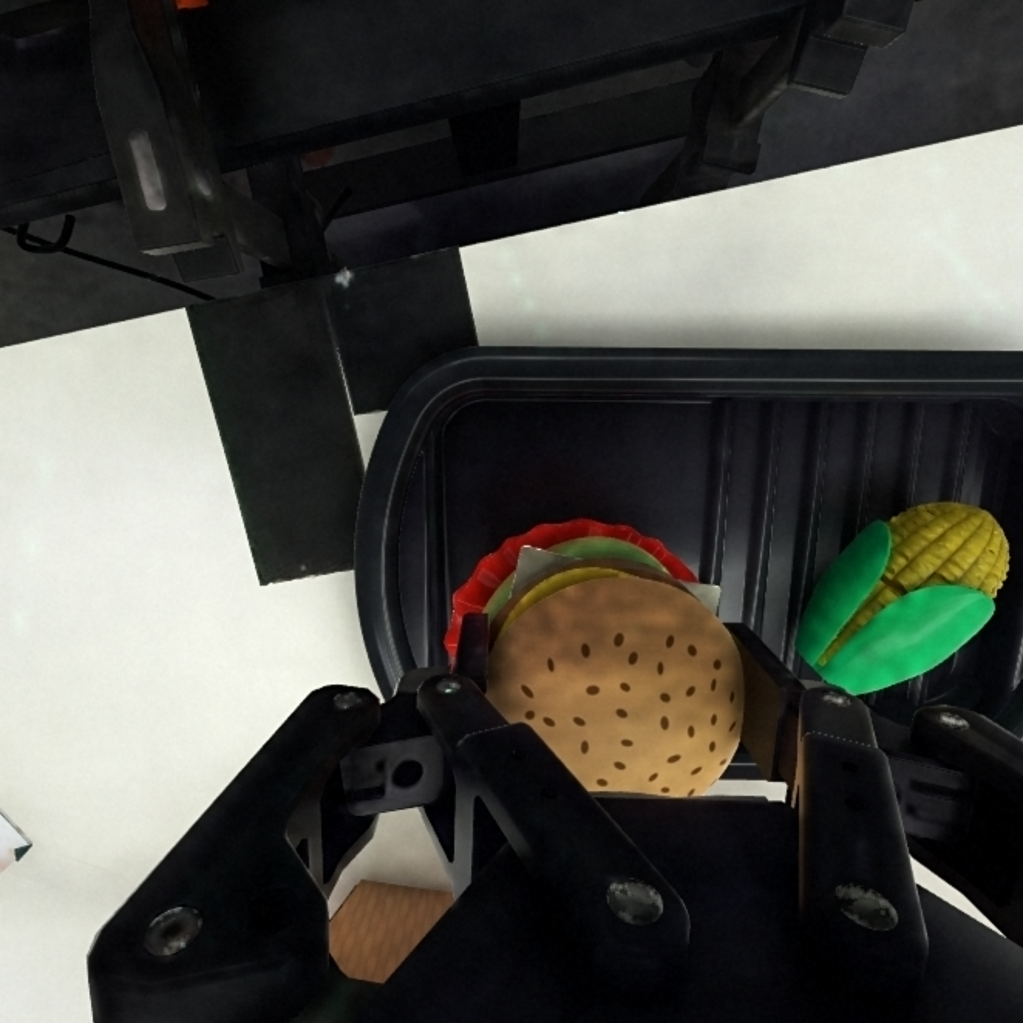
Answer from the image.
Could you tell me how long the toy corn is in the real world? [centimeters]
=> 7.5 cm or so.
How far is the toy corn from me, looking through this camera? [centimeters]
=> Depth: 20.0 cm.
